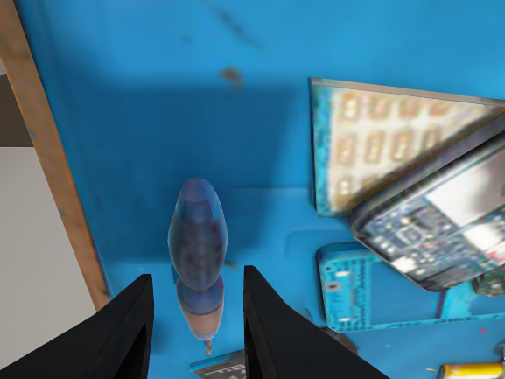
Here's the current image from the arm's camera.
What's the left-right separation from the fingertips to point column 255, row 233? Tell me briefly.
It comes to 1.7 centimetres to the right.

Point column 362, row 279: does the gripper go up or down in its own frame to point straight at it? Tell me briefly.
You'd move down.

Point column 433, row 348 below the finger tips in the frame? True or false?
True.

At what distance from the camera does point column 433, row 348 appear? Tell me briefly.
I'd say 21.7 centimetres.

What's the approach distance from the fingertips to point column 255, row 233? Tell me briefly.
Estimated 1.6 centimetres.

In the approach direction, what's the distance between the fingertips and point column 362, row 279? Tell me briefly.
Roughly 1.7 centimetres.

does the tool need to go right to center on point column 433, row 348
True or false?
true

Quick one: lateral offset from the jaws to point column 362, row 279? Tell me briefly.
I'd say 5.4 centimetres to the right.

